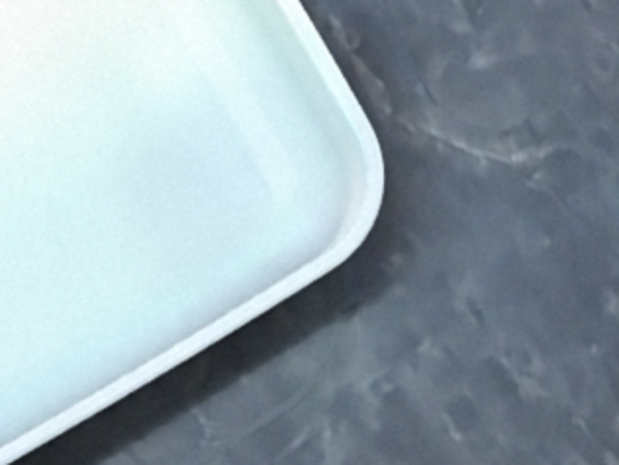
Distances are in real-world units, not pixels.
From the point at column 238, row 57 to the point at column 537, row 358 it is 0.2 m.
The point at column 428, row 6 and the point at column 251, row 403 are 0.2 m apart.
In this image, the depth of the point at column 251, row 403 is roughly 2.3 m.
